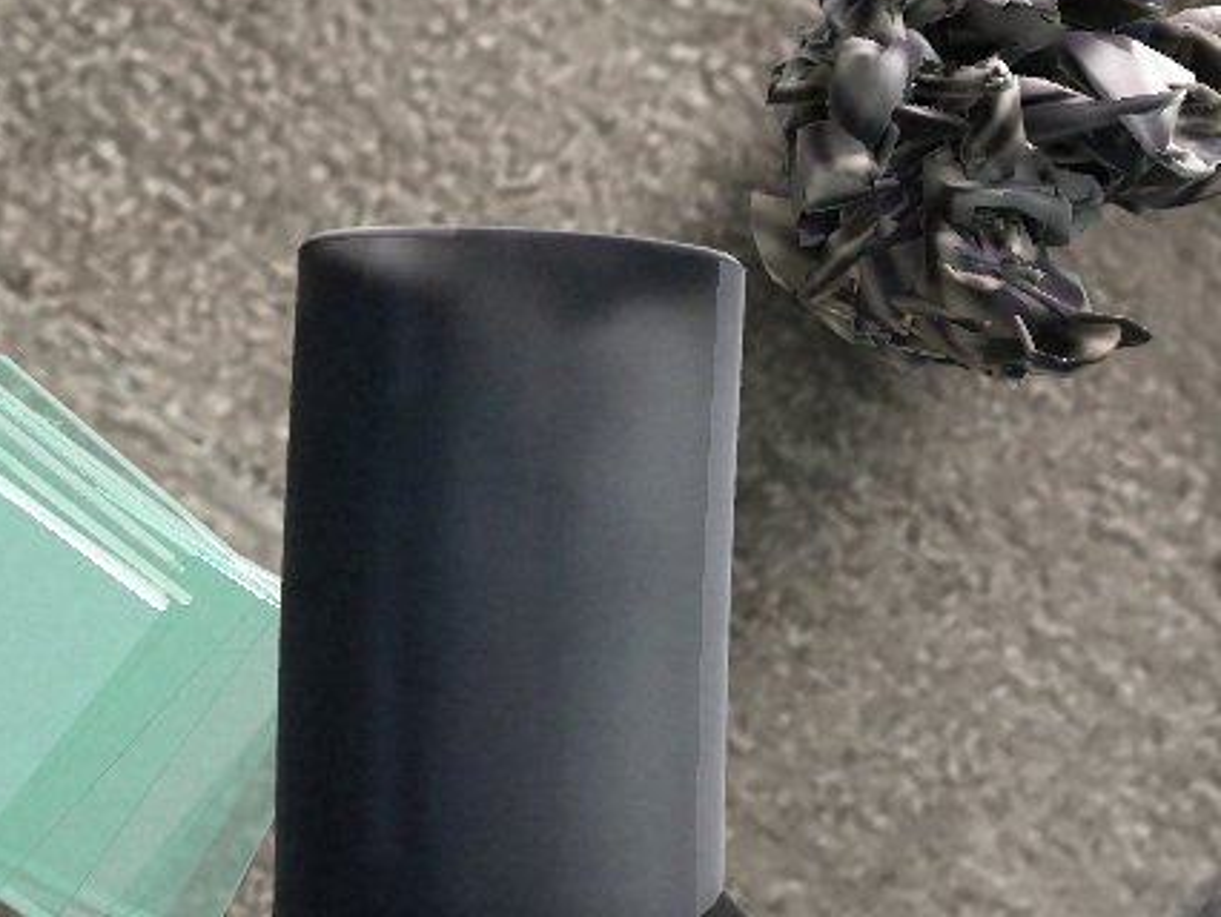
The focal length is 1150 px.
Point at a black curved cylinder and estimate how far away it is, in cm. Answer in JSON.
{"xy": [563, 763], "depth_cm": 8.2}
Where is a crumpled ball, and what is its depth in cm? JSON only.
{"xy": [950, 130], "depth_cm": 18.6}
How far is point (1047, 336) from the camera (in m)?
0.188
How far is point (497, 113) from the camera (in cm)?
22.5
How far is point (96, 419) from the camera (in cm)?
21.7
